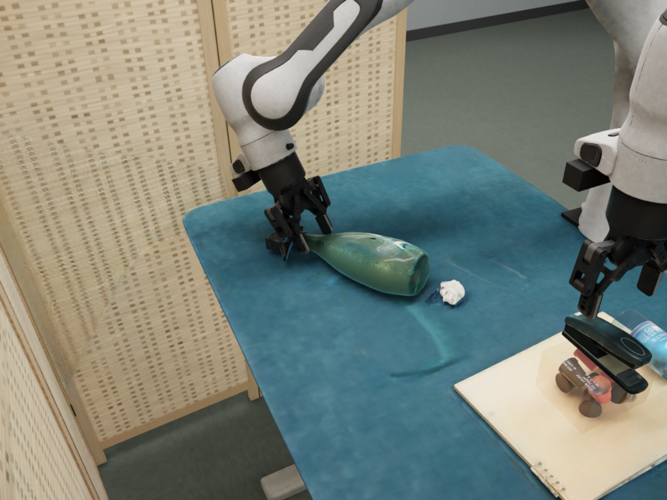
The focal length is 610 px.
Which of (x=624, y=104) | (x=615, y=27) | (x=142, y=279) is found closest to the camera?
(x=615, y=27)

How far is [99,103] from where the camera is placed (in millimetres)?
1183

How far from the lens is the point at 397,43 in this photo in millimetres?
1495

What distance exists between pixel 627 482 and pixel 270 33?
1.054m

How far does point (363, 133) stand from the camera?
1.570m

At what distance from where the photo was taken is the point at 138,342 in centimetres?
150.3

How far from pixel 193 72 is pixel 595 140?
2.827ft

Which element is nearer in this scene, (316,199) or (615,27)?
(615,27)

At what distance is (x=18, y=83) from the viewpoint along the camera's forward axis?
1090 millimetres

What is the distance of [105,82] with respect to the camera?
3.840 ft

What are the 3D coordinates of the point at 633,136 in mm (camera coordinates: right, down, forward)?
(288, -109, 583)

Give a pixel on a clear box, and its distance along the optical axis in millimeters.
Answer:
[596, 400], 732 millimeters

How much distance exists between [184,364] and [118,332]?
22.1 centimetres

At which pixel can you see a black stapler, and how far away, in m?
[590, 339], 0.772 m

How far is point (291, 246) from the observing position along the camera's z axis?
110.3cm

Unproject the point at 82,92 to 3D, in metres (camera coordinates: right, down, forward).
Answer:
(-0.478, -0.300, 1.156)

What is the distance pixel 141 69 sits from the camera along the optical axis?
1192 millimetres

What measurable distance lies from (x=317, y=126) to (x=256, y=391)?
0.806m

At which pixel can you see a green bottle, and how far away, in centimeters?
[374, 253], 98.8 centimeters

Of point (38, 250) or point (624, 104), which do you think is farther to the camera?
point (38, 250)
